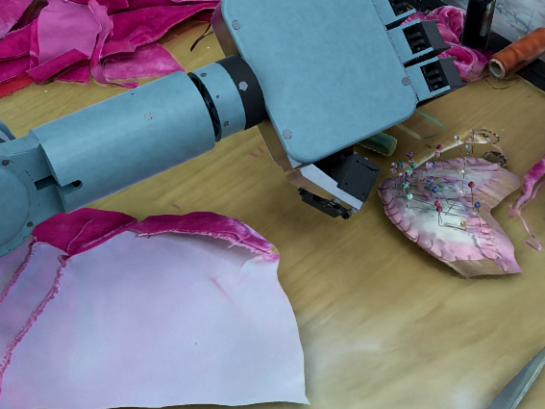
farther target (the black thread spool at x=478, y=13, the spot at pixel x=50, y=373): the black thread spool at x=478, y=13
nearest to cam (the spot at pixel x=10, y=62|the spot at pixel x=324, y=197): the spot at pixel x=324, y=197
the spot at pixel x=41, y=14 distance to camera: 72.2 centimetres
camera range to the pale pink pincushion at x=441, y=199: 59.6 centimetres
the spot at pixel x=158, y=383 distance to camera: 53.5 centimetres
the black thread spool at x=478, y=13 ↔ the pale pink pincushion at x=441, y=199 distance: 16.2 centimetres
